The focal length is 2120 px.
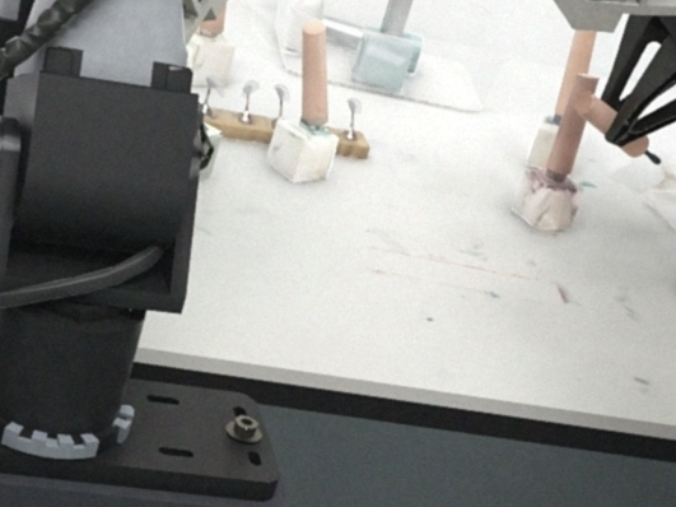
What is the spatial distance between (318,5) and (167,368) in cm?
44.2

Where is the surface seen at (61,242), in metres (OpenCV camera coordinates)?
(-0.111, -0.004, 0.852)

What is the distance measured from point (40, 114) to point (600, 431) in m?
0.390

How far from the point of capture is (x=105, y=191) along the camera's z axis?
0.834 m

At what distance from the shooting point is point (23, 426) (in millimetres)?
857

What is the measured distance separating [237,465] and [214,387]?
140 millimetres

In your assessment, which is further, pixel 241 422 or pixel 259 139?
pixel 259 139

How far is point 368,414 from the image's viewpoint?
3.461 ft

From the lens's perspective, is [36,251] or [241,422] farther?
[241,422]

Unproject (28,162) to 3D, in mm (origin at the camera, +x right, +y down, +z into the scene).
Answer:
(-121, -35, 822)

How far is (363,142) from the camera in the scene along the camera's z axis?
1.287m

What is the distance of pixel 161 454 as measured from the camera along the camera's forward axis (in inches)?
34.85

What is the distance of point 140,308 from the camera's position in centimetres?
85.4

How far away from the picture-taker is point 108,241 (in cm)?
85.1

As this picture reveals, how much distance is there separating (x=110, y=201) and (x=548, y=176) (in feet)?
1.569

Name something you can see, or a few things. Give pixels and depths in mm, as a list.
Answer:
- wooden strip (251, 126): 1261 mm
- polish bottle (549, 194): 1252 mm

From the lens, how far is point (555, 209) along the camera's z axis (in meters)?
1.260

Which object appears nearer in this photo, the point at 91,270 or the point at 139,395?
the point at 91,270
